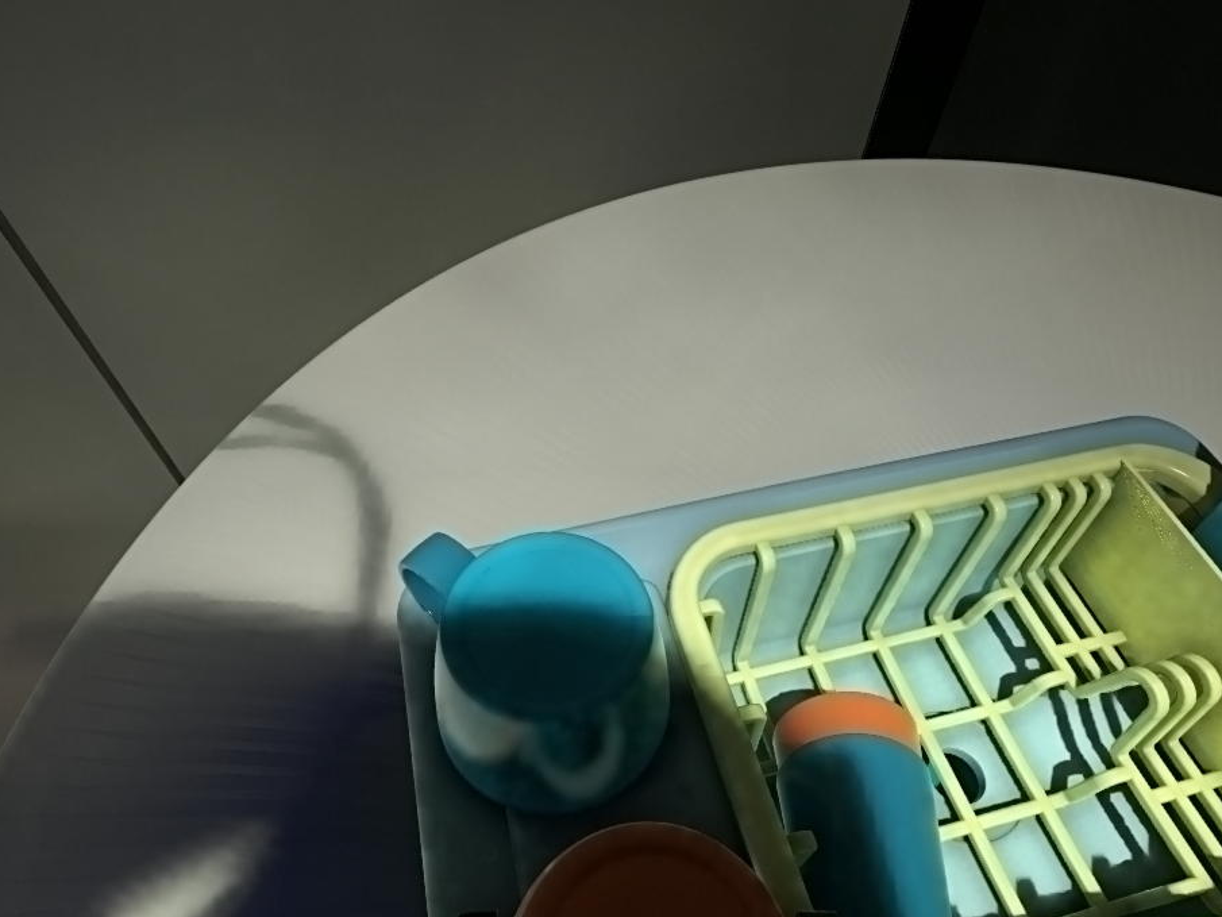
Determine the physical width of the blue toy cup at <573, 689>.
5 centimetres.
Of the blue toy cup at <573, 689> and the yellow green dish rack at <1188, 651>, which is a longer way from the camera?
The yellow green dish rack.
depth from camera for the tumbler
21 centimetres.
